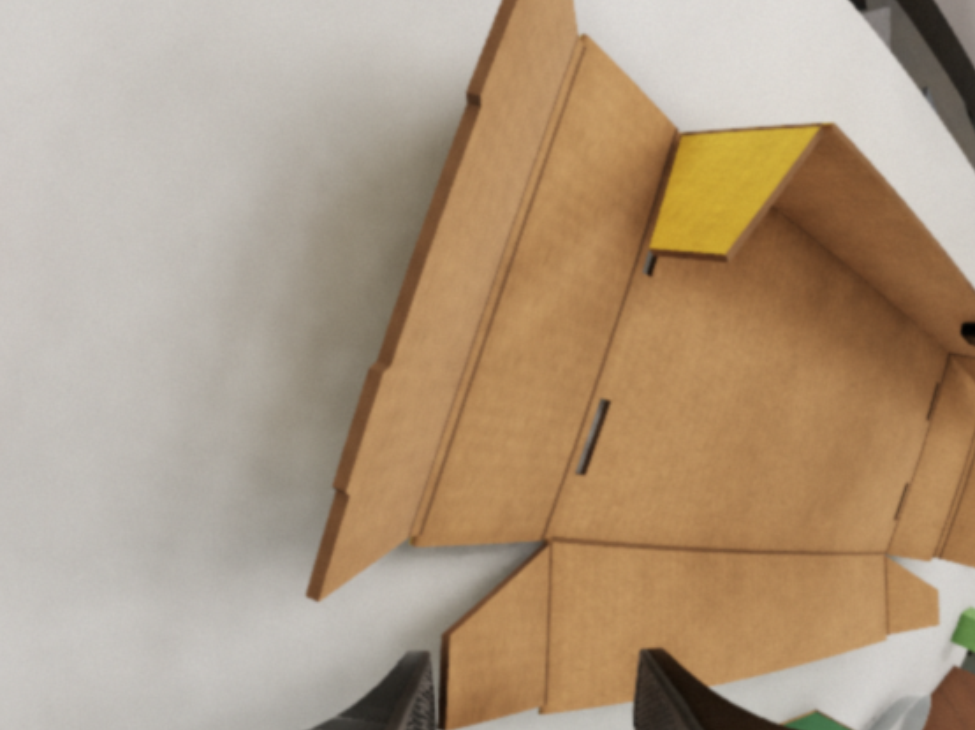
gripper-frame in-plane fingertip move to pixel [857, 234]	right 12.6 centimetres, up 11.8 centimetres
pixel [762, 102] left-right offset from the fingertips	right 8.8 centimetres
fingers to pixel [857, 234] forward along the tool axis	9.3 centimetres
